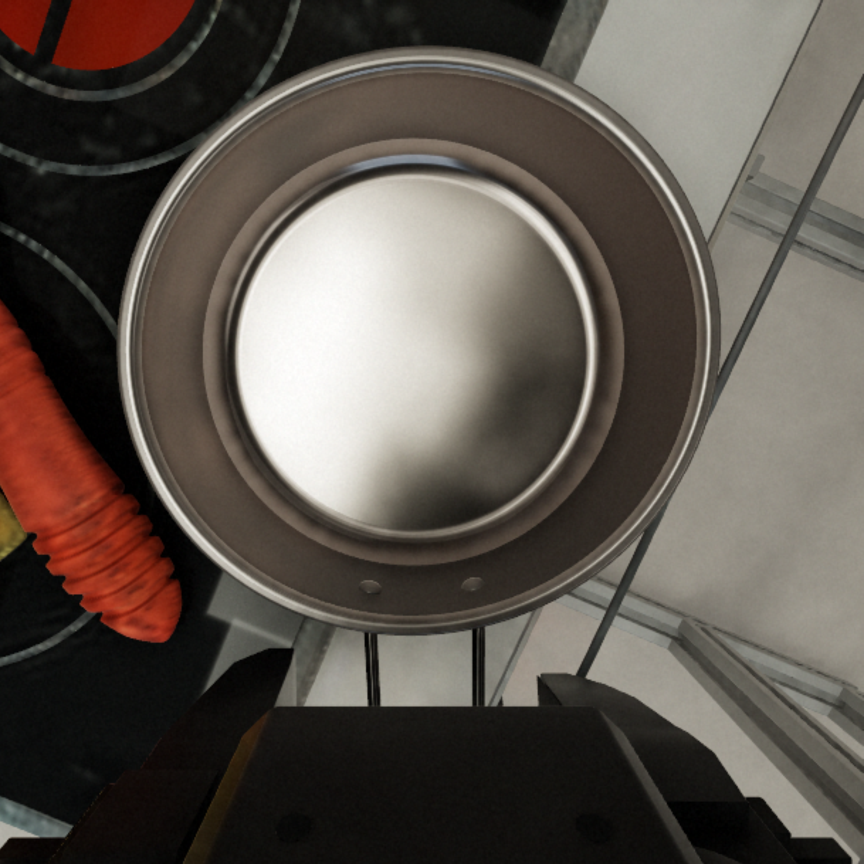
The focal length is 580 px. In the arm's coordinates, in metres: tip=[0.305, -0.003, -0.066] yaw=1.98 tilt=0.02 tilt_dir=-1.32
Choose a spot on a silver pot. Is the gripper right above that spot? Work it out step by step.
Silver pot: pixel (436, 241)
Where the gripper would land: (420, 632)
Error right in the picture: about 0.002 m
Error up in the picture: about 0.088 m
Picture right, in the arm's axes = (cos(yaw), sin(yaw)) = (cos(1.98), sin(1.98)) = (-0.398, 0.917)
Picture up, in the arm's axes = (-sin(yaw), cos(yaw)) = (-0.917, -0.398)
Move = error right * picture right + error up * picture up = 0.002 * (-0.398, 0.917) + 0.088 * (-0.917, -0.398) = (-0.081, -0.033) m
New position = tip + move = (0.305, -0.003) + (-0.081, -0.033) = (0.224, -0.036) m
Distance to move = sqrt((-0.081)^2 + (-0.033)^2) = 0.087 m
Lined up (within 0.02 m)? 0.087 >= 0.02, so no
